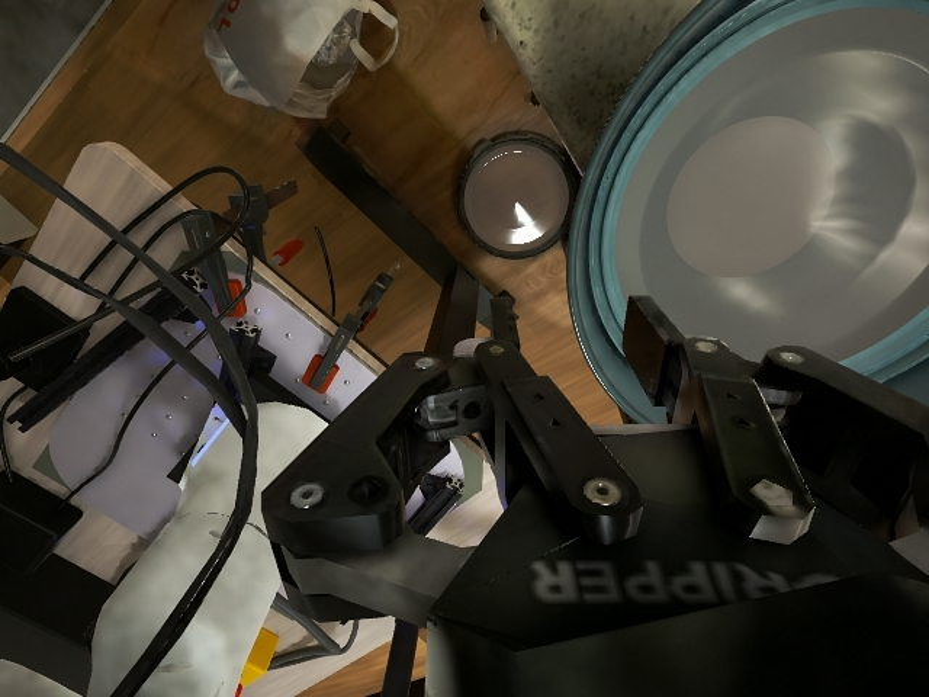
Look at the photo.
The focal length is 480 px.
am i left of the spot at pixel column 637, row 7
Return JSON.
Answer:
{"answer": true}
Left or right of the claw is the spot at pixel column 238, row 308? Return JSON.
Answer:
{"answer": "left"}
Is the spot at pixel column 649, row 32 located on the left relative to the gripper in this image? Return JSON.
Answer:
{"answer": false}
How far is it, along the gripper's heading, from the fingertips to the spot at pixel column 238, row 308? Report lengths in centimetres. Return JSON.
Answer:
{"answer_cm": 29.3}
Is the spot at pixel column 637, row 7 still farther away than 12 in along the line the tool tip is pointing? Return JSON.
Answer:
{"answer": false}
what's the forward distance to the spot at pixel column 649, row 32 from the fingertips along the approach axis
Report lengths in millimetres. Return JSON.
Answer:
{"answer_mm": 222}
